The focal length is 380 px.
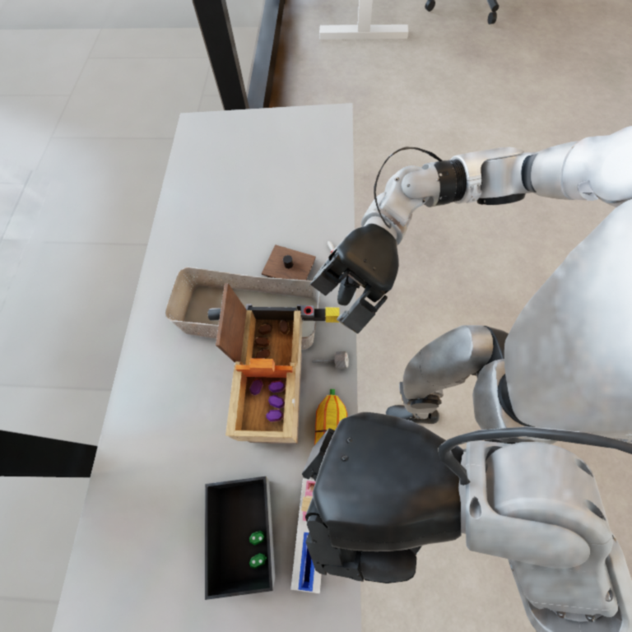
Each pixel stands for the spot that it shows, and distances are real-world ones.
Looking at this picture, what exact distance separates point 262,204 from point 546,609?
0.710 meters

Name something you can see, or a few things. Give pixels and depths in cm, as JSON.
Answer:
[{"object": "bin", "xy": [229, 576], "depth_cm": 50.0}]

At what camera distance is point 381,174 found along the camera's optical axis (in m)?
1.748

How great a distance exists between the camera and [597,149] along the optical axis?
0.391m

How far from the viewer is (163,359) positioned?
634mm

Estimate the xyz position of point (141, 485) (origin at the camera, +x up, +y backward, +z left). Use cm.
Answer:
(-25.0, -55.5, 25.7)

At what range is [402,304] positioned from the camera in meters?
1.476

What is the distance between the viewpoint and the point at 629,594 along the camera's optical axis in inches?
7.90

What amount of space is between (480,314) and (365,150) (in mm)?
956

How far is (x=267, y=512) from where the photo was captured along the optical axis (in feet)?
1.602

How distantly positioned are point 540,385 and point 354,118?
1823 mm

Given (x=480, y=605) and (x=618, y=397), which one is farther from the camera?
(x=480, y=605)

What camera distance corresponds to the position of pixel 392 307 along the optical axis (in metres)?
1.474

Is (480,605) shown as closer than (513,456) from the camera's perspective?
No

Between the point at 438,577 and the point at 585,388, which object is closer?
the point at 585,388

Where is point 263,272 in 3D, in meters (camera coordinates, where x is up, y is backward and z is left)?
(0.077, -0.674, 0.093)

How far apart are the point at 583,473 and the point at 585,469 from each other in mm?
12

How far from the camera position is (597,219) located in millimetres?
1603
